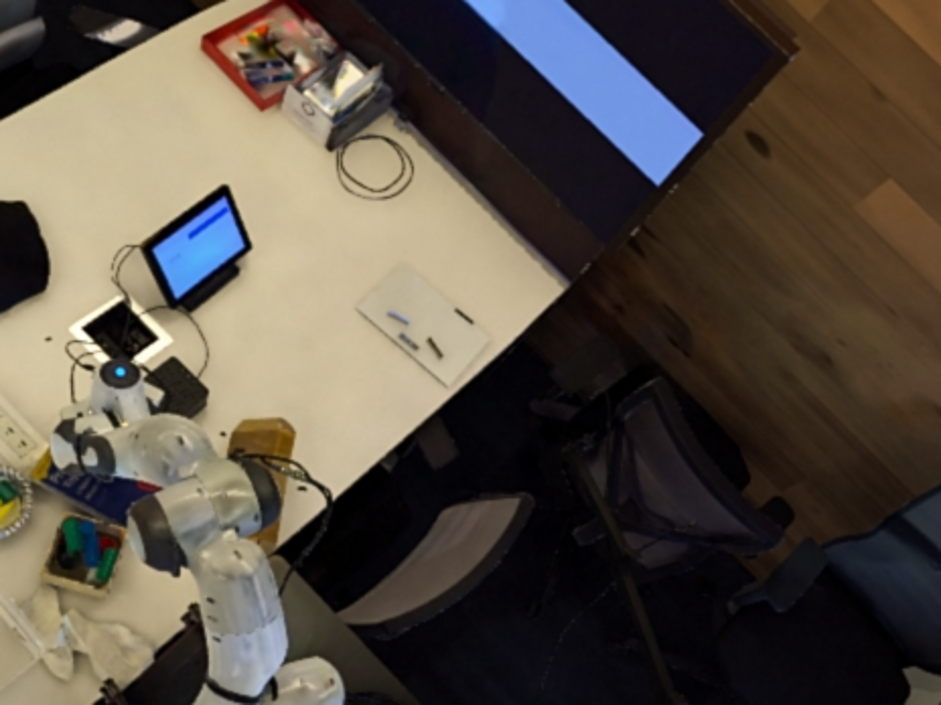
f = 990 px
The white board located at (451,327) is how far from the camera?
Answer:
2.50 m
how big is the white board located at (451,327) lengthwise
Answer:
0.29 m
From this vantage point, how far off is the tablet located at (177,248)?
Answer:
2.18 m
